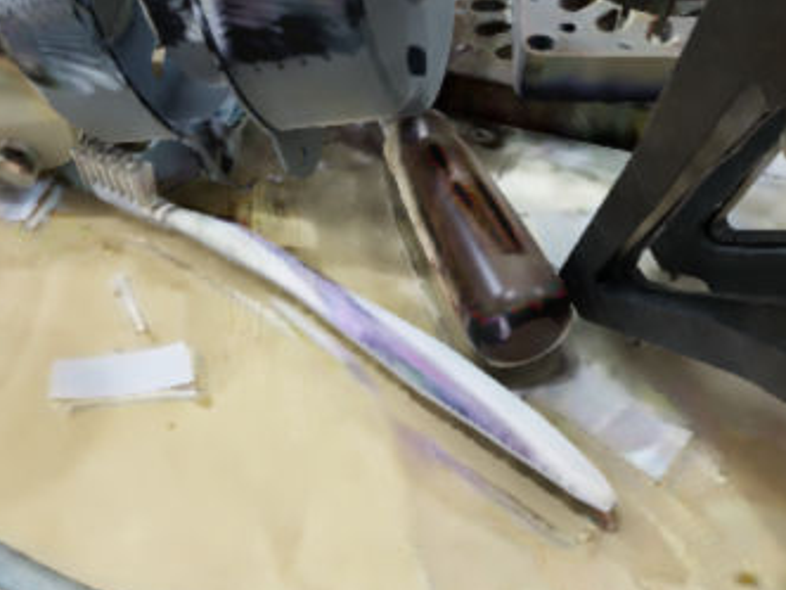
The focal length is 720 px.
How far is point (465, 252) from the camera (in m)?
0.142
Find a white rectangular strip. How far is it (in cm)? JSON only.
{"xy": [74, 380], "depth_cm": 15.5}
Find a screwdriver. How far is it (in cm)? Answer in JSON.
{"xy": [507, 306], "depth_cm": 13.2}
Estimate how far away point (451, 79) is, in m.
0.185
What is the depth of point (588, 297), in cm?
13.7
